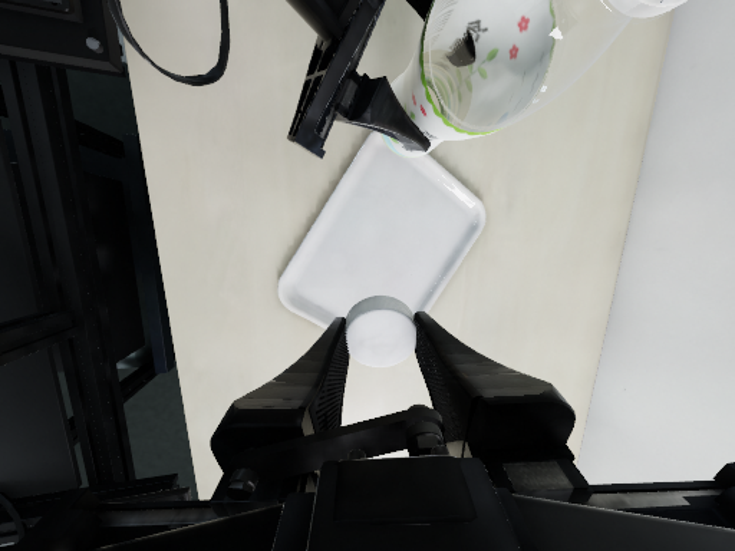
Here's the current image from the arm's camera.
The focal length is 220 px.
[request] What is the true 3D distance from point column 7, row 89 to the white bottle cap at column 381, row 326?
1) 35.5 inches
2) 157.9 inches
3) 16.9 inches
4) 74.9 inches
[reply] 3)
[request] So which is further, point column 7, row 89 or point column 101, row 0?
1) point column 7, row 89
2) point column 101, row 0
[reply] 1)
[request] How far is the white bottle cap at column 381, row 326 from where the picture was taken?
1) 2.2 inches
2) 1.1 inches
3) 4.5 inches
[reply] 3)
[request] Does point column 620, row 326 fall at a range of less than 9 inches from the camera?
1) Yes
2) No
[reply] 2)
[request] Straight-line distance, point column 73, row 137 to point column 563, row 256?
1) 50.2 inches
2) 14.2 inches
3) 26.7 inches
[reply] 3)
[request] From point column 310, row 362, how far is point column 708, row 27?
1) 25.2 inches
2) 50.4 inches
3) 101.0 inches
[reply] 1)
